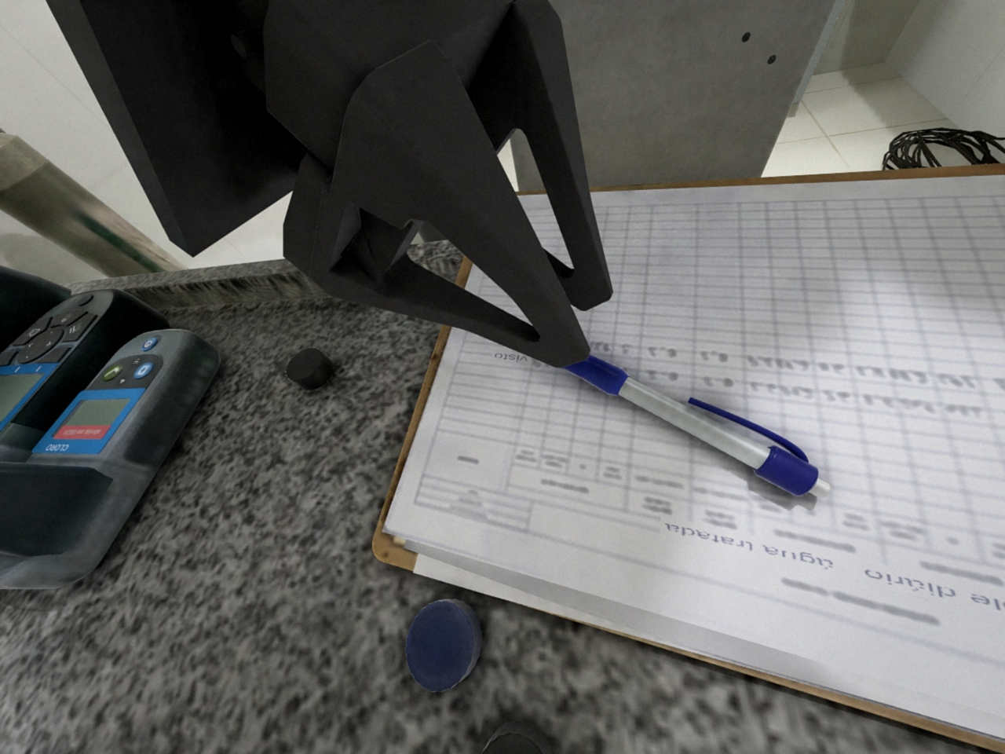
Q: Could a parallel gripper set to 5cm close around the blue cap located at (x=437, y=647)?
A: Yes.
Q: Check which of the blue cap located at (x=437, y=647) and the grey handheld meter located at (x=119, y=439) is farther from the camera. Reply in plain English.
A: Comparing the grey handheld meter located at (x=119, y=439) and the blue cap located at (x=437, y=647), the more distant object is the grey handheld meter.
